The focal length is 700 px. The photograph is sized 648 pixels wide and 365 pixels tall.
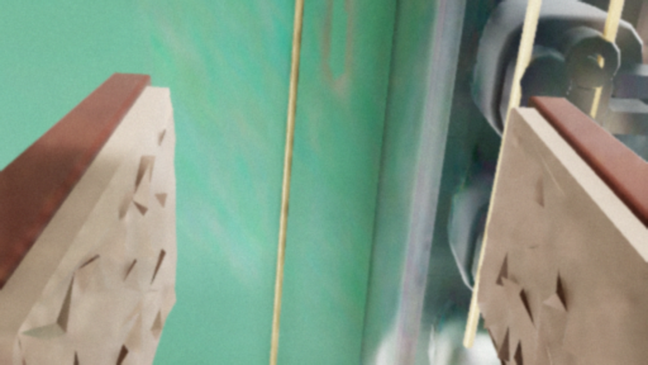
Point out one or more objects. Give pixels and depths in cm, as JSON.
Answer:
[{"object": "long brass rod", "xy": [277, 302], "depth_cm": 23.8}]

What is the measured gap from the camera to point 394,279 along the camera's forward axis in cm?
18.4

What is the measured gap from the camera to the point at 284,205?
0.224m

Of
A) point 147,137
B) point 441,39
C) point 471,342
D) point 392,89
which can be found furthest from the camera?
point 392,89

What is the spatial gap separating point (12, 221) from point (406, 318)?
14.2cm

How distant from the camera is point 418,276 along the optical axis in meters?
0.167

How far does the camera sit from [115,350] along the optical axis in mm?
49

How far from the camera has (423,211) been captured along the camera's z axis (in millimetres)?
160

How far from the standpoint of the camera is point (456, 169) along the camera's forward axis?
0.187m

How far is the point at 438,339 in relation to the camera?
198 millimetres

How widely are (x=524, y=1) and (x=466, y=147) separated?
0.040 meters

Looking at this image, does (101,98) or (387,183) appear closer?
(101,98)

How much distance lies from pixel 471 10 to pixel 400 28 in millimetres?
27

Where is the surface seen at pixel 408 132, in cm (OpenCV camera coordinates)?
(2.1, -1.2, 17.2)

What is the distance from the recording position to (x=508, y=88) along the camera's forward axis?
15.1 cm

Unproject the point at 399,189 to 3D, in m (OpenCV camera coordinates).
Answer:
(0.020, 0.002, 0.182)

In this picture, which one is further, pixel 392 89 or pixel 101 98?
pixel 392 89

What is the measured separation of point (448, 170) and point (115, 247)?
0.150 metres
